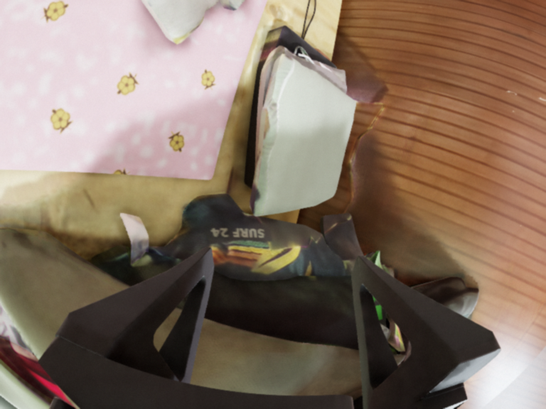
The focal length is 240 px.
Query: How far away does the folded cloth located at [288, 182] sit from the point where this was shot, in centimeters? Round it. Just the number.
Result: 32
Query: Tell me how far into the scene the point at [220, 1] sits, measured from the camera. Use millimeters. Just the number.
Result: 217
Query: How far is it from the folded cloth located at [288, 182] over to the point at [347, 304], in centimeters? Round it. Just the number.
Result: 18
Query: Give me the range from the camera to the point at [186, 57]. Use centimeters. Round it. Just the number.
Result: 23
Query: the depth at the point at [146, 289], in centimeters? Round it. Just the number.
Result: 6
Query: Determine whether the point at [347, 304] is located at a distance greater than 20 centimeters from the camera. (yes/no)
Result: Yes.
